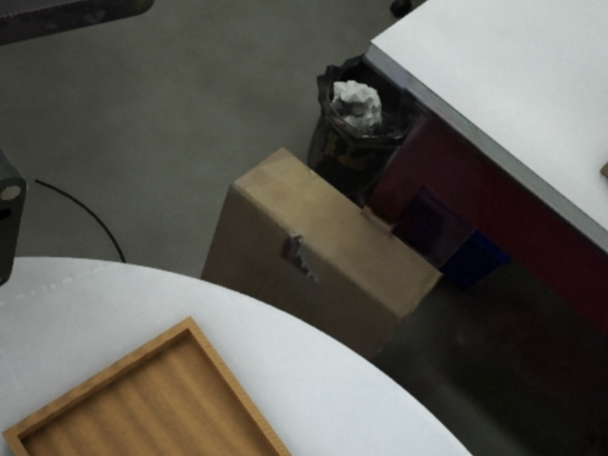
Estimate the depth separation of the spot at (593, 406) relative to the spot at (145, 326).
0.91 meters
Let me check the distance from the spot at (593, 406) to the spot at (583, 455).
0.11 meters
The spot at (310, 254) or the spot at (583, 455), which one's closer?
The spot at (310, 254)
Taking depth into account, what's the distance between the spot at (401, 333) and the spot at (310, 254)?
0.56 meters
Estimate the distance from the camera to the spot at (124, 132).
1.57 meters
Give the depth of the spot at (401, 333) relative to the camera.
1.48 meters
